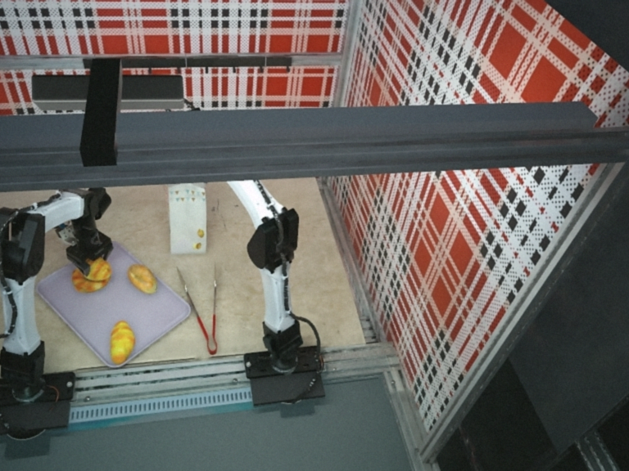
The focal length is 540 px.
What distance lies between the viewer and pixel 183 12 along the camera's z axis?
1479 millimetres

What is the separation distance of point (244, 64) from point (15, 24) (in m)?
0.621

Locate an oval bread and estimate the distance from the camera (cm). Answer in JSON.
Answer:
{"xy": [150, 284], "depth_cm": 148.9}

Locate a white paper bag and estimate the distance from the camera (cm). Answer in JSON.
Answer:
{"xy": [191, 204], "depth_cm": 150.1}

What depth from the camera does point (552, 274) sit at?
794 mm

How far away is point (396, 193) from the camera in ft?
4.582

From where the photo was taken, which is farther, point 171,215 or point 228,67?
point 228,67

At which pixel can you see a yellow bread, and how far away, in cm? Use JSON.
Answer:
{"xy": [119, 339], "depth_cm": 135.5}

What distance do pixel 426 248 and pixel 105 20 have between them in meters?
1.047

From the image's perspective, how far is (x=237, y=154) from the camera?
1.731ft

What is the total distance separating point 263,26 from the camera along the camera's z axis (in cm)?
156.0

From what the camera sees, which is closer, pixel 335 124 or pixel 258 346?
pixel 335 124

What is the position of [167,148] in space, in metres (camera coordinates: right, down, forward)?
(-0.144, -0.085, 0.522)

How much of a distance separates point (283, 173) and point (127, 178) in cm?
15.4

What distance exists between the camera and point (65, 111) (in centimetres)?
163.1

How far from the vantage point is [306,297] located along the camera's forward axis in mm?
1572

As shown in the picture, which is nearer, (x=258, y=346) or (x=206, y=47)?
(x=258, y=346)

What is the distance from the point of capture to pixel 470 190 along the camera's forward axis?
104.0 cm

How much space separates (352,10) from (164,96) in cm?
109.1

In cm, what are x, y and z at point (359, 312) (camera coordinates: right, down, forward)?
(13.4, 23.1, 162.5)
